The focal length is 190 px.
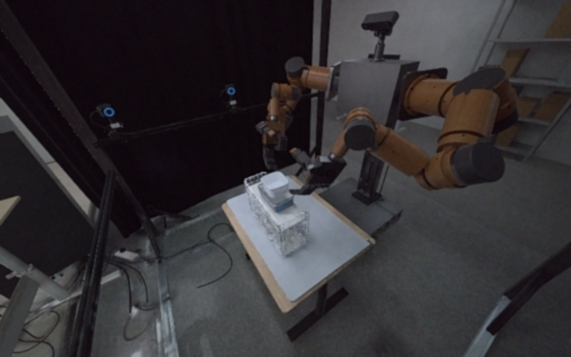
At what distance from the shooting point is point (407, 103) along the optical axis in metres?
0.851

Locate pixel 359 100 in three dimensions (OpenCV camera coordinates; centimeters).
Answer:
(39.7, -42.1, 105.1)

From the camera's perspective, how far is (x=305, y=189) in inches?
30.63

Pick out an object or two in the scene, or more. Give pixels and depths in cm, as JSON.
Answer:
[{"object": "white wire basket", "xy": [282, 228], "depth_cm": 87.3}, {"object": "blue rimmed container", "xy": [286, 196], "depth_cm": 94.3}]

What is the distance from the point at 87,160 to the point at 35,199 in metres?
0.394

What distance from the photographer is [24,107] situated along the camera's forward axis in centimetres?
109.2

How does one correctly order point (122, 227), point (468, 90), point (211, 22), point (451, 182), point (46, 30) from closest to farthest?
point (451, 182) → point (468, 90) → point (46, 30) → point (211, 22) → point (122, 227)

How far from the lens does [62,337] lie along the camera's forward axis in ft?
4.252

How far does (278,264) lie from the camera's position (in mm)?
951

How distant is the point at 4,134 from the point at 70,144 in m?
0.274

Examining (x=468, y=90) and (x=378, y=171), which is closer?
(x=468, y=90)

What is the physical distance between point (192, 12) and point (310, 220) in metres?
1.763

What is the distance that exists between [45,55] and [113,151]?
26.90 inches

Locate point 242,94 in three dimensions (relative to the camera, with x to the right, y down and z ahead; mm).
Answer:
(-434, -846, 1953)

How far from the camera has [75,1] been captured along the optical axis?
1.158 metres

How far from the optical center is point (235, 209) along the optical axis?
128.2cm

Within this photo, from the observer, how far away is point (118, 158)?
1676 mm

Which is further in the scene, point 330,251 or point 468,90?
point 330,251
